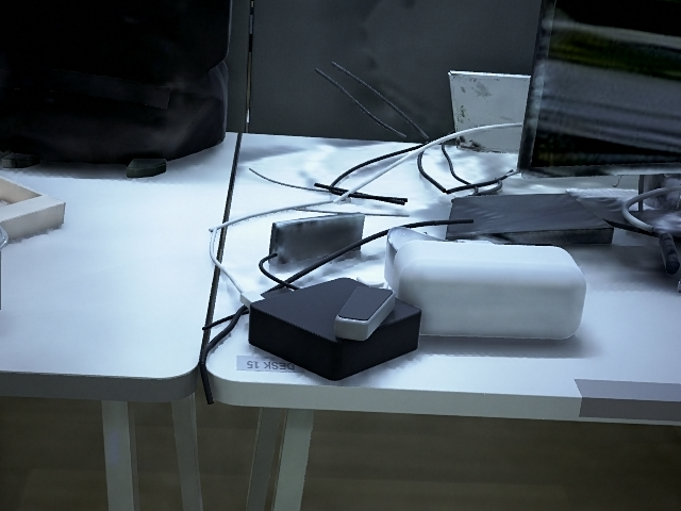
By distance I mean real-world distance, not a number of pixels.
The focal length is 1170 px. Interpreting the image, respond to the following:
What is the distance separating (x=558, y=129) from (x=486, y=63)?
0.415 meters

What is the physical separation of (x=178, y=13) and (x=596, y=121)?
0.559 m

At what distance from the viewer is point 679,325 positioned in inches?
47.40

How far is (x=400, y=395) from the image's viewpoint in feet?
3.407

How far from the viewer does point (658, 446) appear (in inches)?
93.86

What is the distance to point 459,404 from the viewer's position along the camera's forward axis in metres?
1.044

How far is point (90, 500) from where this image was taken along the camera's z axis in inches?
81.61

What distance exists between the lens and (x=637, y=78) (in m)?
1.328

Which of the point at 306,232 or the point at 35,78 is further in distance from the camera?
the point at 35,78

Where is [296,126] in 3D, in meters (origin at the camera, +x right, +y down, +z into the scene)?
(-0.066, -0.194, 1.750)

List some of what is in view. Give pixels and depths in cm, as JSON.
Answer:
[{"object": "small rectangular block", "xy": [371, 300], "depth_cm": 106.1}, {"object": "small computer", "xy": [293, 322], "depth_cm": 105.5}]

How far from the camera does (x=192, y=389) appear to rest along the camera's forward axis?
1.051 m

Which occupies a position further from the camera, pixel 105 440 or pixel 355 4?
pixel 355 4

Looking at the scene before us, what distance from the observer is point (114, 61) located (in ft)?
4.968

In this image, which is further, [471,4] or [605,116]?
[471,4]

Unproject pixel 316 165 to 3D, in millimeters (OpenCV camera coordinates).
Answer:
(-33, -124, 1612)

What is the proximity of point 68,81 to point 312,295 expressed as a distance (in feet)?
1.879

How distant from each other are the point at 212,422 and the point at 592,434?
78.1cm
